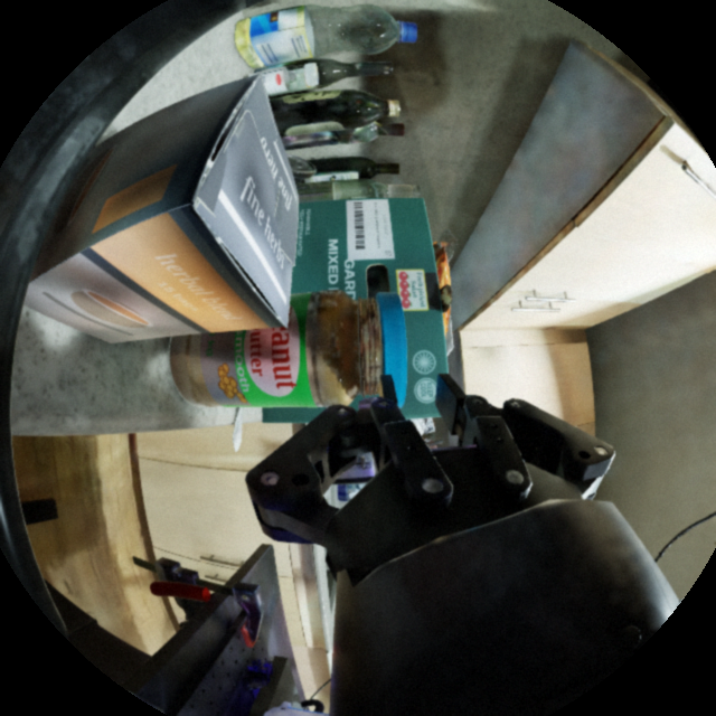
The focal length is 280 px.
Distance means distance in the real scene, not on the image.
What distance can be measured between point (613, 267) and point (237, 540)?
4.718 feet

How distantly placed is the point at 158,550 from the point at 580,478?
1.366 m

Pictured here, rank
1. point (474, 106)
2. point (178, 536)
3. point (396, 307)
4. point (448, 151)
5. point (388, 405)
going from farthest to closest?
point (178, 536) > point (448, 151) > point (474, 106) > point (396, 307) > point (388, 405)

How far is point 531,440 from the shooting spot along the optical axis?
10.9cm

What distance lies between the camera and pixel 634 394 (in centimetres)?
100.9

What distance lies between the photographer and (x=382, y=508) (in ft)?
0.223

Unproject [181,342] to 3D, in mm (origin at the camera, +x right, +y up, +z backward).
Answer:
(-145, 12, -198)

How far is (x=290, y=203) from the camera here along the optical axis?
0.416ft

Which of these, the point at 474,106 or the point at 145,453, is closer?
the point at 474,106

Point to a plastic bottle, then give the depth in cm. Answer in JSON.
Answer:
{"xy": [382, 43], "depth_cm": 22.4}

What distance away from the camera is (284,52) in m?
0.229

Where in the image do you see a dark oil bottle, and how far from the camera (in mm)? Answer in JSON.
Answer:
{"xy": [342, 110], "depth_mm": 338}

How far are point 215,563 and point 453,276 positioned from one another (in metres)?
1.551

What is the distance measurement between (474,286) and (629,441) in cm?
136.4

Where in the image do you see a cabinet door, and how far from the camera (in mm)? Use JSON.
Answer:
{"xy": [632, 281], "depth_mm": 548}

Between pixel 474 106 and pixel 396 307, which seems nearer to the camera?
pixel 396 307

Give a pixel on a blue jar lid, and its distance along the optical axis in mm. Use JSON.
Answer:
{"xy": [394, 357], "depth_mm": 180}

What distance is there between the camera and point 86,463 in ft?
2.064

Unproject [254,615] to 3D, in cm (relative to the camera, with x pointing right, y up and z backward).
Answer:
(-12.0, -29.9, -20.9)

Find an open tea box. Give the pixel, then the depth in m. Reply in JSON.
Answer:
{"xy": [93, 254], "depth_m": 0.054}

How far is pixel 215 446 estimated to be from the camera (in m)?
0.828

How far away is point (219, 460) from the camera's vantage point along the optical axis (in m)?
0.820
